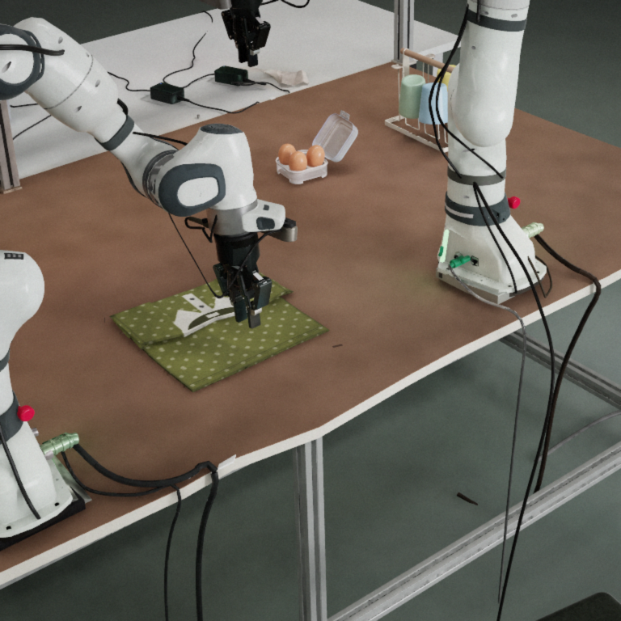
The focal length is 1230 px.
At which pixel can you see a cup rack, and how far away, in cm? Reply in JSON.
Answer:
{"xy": [430, 56], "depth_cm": 308.1}

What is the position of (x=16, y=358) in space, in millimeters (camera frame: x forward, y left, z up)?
(2262, 539, -88)

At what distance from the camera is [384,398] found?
2.165 metres

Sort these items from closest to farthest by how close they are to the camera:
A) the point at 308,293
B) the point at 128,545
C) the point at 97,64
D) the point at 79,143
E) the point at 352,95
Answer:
the point at 97,64, the point at 308,293, the point at 128,545, the point at 79,143, the point at 352,95

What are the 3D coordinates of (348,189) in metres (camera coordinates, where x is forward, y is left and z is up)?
(2.824, -0.086, 0.277)

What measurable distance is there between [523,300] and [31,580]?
1.284 metres

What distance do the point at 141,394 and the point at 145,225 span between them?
2.110 feet

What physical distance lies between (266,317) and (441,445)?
3.219 ft

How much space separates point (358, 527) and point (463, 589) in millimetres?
307

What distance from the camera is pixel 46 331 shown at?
2.338 m

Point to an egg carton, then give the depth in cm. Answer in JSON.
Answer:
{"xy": [337, 138], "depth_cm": 293.4}

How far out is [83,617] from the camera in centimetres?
269.1

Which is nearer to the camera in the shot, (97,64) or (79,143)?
(97,64)

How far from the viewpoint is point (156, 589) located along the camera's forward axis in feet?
9.043

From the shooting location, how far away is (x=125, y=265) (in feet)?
8.360

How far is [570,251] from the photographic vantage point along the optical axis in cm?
255.2

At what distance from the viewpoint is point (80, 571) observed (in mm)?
2813

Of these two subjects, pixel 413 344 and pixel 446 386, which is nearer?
pixel 413 344

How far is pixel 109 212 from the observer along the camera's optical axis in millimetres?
2758
